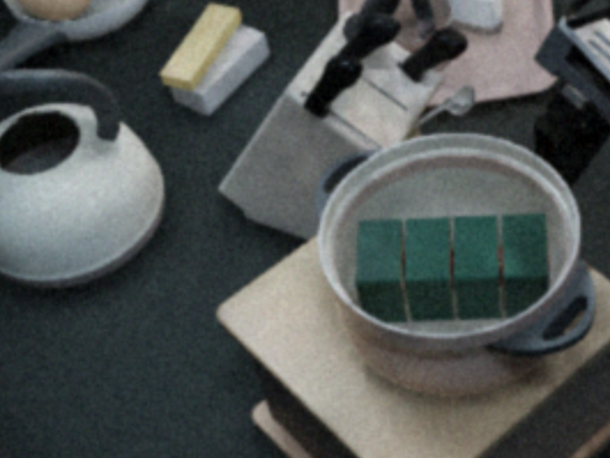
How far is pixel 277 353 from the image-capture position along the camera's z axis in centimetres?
57.2

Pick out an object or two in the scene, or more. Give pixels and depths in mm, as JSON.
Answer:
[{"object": "white kettle", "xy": [65, 203], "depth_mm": 730}]

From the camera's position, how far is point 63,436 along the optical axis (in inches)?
27.28

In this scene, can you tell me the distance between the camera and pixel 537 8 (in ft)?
2.79

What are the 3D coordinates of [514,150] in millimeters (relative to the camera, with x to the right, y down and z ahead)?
(98, -36, 554)

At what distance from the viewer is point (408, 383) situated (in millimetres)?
532

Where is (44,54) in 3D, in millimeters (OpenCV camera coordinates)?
(-187, -127, 907)

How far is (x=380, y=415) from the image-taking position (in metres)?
0.54

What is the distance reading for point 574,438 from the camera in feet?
1.98

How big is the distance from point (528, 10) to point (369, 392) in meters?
0.40

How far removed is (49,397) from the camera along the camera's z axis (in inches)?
28.03

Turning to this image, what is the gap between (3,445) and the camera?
696mm
